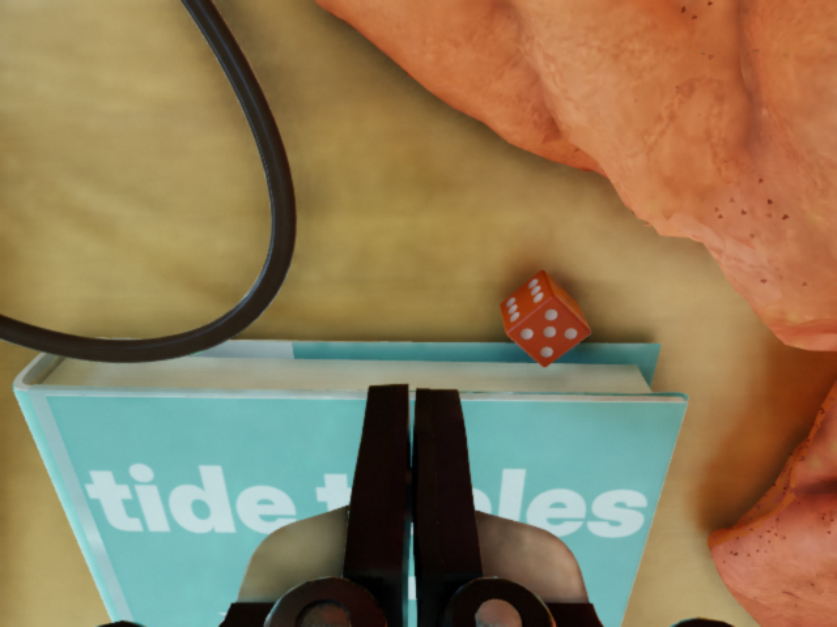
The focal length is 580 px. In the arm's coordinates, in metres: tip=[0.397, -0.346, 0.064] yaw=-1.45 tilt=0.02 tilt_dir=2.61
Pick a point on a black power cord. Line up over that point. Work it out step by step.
Black power cord: pixel (229, 48)
Going straight down, the gripper lands at: (416, 288)
Gap right in the picture ≈ -0.032 m
Gap up in the picture ≈ 0.057 m
Picture right, in the arm's axes = (cos(yaw), sin(yaw)) = (cos(-1.45), sin(-1.45)) = (0.121, -0.993)
Picture up, in the arm's axes = (-sin(yaw), cos(yaw)) = (0.993, 0.121)
Move = gap right * picture right + gap up * picture up = -0.032 * (0.121, -0.993) + 0.057 * (0.993, 0.121) = (0.053, 0.039) m
Target = tip + move = (0.397, -0.346) + (0.053, 0.039) = (0.450, -0.307) m
Length of the move = sqrt(0.053^2 + 0.039^2) = 0.066 m
Already lined up (within 0.02 m)? 0.066 >= 0.02, so no
